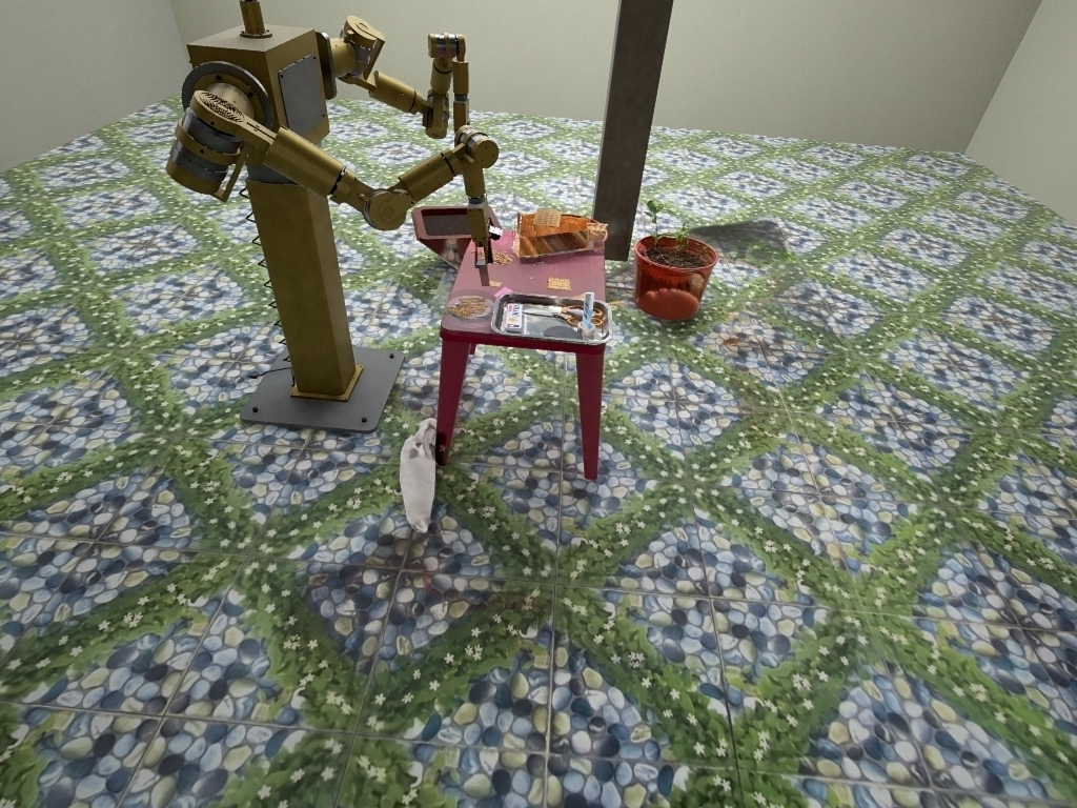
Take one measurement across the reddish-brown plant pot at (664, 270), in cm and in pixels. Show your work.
Actual size ≈ 30.7 cm
Edges: (636, 270), (712, 270)
Size in the image = 712 − 636 = 76 px
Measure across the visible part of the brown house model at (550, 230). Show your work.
Actual size ≈ 29.3 cm
Edges: (512, 236), (603, 224)
Size in the image = √((603 − 512)² + (236 − 224)²) = 92 px
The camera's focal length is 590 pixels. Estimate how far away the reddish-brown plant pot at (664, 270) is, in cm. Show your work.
Distance = focal length × actual size / size in the image = 590 × 30.7 / 76 = 238.3 cm
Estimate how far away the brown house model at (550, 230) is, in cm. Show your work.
Distance = focal length × actual size / size in the image = 590 × 29.3 / 92 = 187.9 cm
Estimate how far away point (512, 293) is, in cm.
162.1
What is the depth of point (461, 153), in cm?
132.3
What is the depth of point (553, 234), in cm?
182.1
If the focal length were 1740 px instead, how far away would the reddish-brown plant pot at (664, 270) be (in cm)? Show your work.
Distance = focal length × actual size / size in the image = 1740 × 30.7 / 76 = 702.9 cm
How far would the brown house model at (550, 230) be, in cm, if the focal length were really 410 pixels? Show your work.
Distance = focal length × actual size / size in the image = 410 × 29.3 / 92 = 130.6 cm
